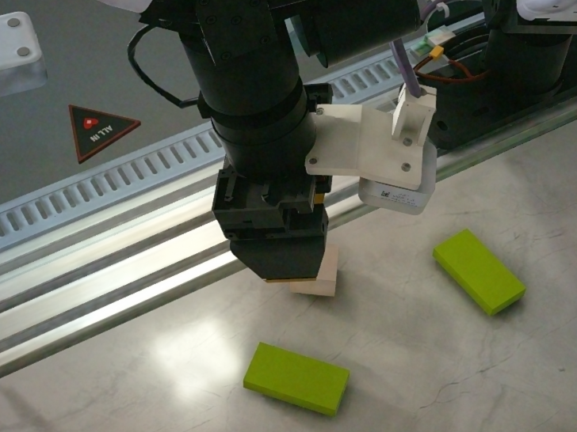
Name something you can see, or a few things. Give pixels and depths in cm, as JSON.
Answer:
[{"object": "green toy brick", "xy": [479, 263], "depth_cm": 78.6}]

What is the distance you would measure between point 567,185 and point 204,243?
281 mm

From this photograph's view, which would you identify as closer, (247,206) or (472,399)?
(247,206)

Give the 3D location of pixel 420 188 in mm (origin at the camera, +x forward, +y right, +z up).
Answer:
(658, 78, 16)

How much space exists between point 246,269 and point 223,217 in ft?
0.460

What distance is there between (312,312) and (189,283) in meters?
0.091

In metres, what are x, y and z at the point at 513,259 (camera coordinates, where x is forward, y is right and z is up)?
(0.807, 0.163, -0.031)

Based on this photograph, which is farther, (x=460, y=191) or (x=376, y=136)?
(x=460, y=191)

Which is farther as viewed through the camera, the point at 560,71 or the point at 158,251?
the point at 560,71

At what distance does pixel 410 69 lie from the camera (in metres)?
0.658

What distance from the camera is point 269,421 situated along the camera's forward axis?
72.3cm

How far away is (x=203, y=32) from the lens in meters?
0.549

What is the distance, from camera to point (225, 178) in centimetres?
67.5

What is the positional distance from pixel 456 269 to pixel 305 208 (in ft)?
0.571

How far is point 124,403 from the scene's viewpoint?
2.393ft

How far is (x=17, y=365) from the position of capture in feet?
2.475

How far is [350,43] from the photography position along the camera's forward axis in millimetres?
607

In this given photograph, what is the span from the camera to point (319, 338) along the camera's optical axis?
0.763 metres
